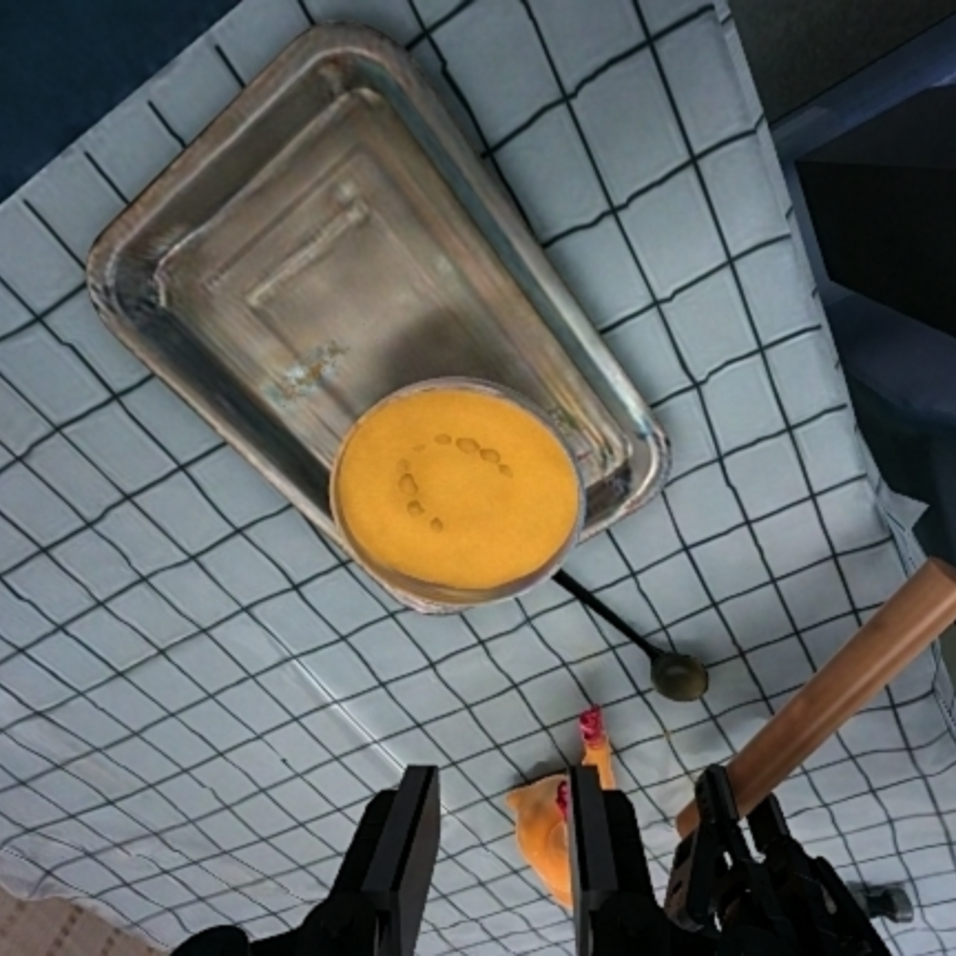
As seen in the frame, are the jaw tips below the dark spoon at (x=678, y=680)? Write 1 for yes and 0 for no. 1.
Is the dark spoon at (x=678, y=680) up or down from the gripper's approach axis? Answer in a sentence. Shift down.
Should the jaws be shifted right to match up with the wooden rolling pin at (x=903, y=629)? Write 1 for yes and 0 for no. 1
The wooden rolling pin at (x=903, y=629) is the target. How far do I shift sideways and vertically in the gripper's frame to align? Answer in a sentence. Go 7.5 in right and 1.1 in down.
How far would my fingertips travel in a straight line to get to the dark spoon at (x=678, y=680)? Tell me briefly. 11.4 in away.
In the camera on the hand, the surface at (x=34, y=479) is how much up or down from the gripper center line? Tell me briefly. About 1.5 in up.
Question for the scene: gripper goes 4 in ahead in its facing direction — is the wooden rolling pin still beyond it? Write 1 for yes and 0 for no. 1
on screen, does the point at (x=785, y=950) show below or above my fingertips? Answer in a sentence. The point at (x=785, y=950) appears below the fingertips in the photo.
